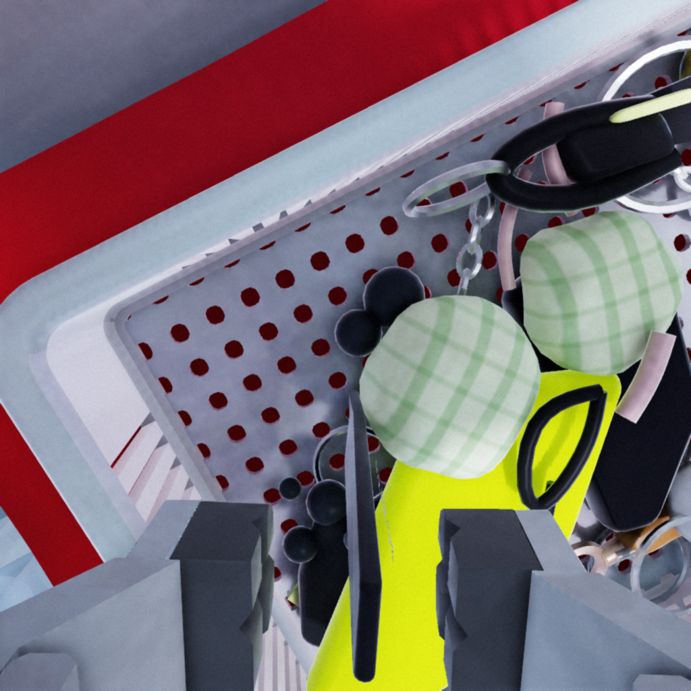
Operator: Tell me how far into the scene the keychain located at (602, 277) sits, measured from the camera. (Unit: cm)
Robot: 11.7
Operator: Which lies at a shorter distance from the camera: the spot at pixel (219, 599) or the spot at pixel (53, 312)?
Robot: spot at pixel (219, 599)
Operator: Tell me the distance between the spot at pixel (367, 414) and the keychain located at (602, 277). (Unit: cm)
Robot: 5.2
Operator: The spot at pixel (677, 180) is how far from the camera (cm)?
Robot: 14.0
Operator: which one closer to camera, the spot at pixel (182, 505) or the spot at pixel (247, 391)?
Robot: spot at pixel (182, 505)
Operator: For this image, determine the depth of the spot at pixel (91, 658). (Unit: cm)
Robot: 6.2
